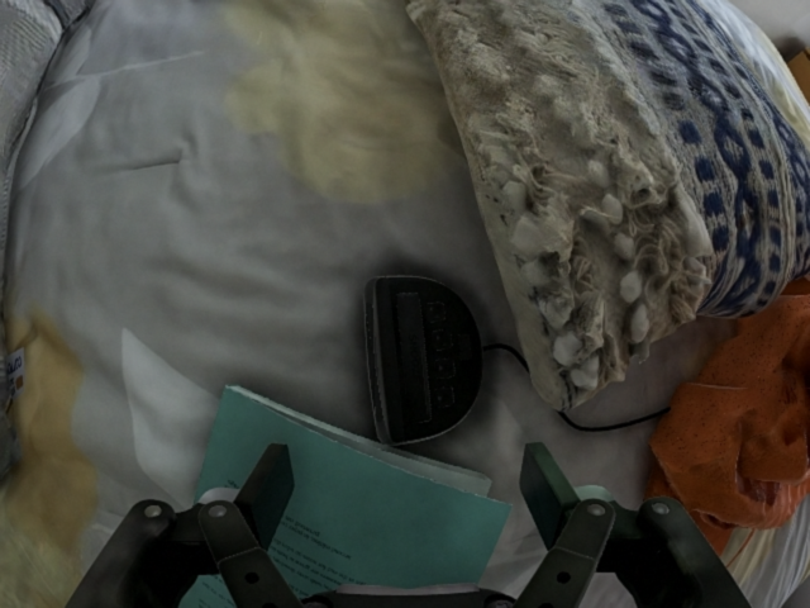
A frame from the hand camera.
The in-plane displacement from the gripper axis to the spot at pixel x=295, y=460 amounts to 5.4 centimetres left and 2.4 centimetres down.
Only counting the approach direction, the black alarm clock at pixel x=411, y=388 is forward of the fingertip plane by 5.0 centimetres.
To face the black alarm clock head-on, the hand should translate 0.3 centimetres right and 0.6 centimetres up.
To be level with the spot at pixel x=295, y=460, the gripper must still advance 2.2 centimetres.
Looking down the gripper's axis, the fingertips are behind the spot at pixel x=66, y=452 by 1.9 centimetres.
